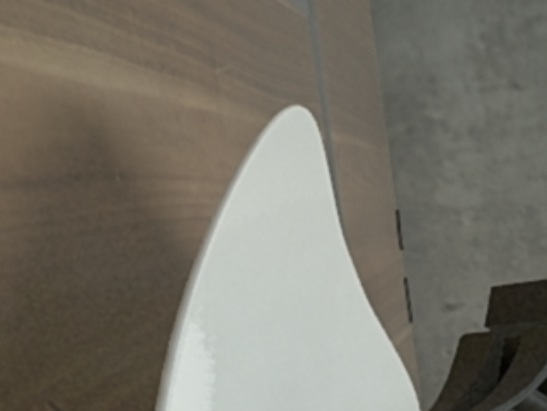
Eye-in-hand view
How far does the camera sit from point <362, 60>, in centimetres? 76.9
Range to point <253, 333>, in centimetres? 23.7
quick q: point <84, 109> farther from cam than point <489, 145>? no
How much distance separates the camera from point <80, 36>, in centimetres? 30.0
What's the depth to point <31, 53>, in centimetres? 26.8
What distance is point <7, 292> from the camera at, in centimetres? 23.4
